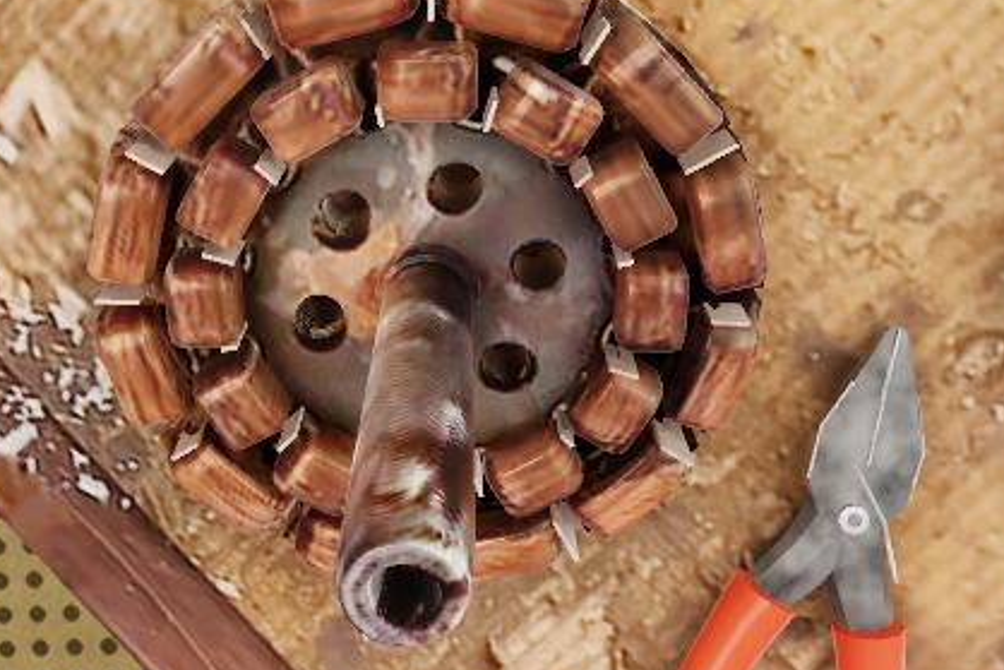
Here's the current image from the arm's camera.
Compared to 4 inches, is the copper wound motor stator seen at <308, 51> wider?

Yep.

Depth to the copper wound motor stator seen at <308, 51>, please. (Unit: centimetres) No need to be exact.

20 centimetres.

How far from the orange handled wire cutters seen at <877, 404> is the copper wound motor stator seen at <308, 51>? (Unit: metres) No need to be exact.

0.14 metres.

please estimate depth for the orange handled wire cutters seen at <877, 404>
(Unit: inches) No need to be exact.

10 inches.

